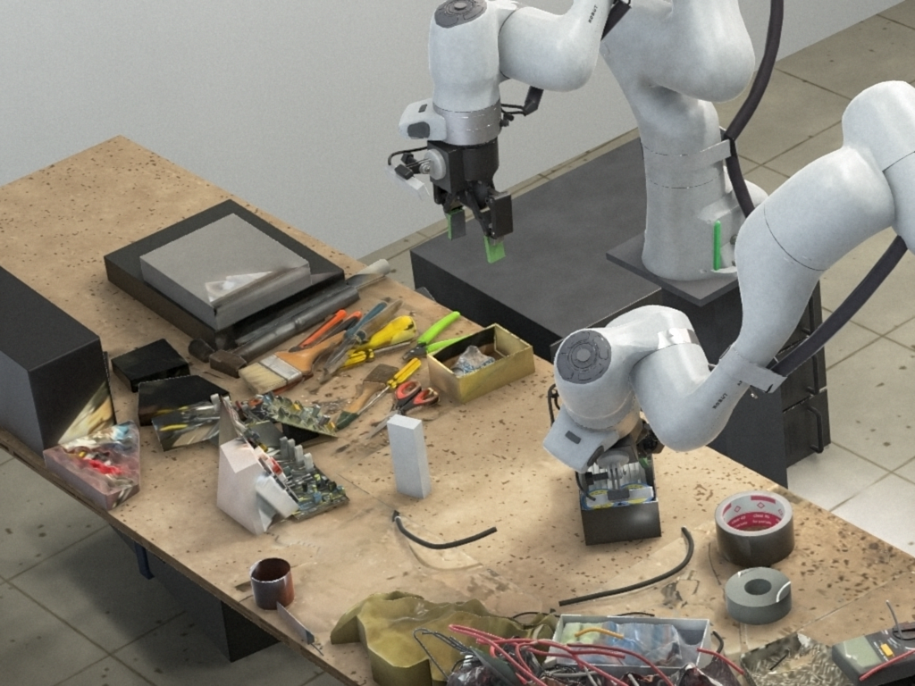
Prompt: Estimate how far from the lens the light grey block is.
Response: 14.6 ft.

Prompt: How far back from the lens is the open gold box near (502, 348)?
Response: 15.6 ft.

Prompt: how big is the open gold box near (502, 348) lengthwise
Response: 0.5 ft.

Prompt: narrower than 0.3 ft, the light grey block?
Response: Yes.

